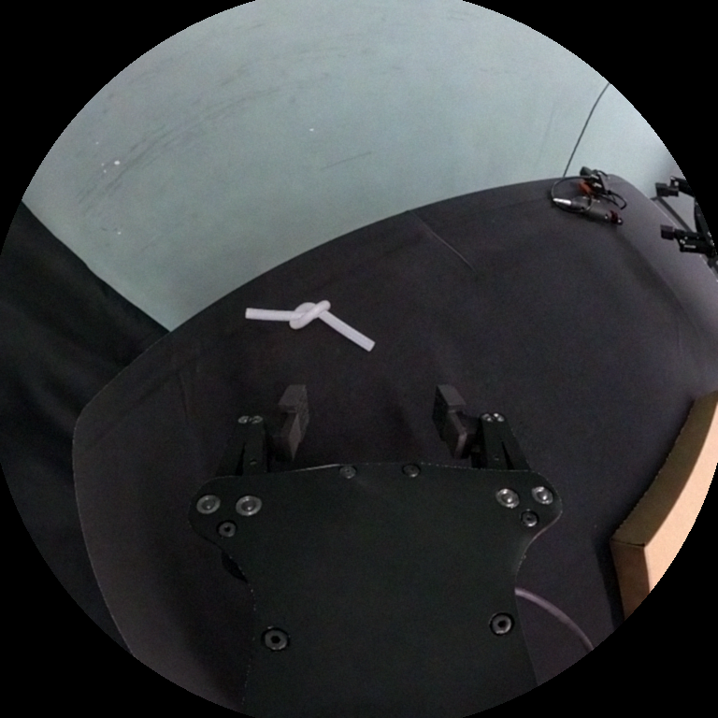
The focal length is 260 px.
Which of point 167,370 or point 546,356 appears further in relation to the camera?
point 167,370

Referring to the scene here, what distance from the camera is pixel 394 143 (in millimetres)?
405

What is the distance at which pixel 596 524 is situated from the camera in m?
0.100

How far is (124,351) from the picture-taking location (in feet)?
1.295

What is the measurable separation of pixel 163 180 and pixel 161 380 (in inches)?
13.99

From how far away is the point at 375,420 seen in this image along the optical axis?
16.4 cm

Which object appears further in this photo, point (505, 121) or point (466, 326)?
point (505, 121)

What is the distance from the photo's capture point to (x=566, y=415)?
139 millimetres

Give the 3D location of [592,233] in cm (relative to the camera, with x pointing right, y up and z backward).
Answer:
(28.7, 15.5, -19.6)

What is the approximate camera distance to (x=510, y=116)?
14.71 inches

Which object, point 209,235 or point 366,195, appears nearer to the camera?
point 209,235

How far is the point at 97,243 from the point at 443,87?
29.68 inches

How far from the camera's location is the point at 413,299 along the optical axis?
0.195m

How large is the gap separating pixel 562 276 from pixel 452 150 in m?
0.510

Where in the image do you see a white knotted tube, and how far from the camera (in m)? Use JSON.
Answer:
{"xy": [296, 318], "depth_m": 0.194}

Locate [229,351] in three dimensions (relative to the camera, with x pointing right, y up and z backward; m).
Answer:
(-0.114, 0.007, -0.207)

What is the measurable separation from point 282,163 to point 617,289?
539 mm

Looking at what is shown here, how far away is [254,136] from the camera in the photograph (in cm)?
29.5
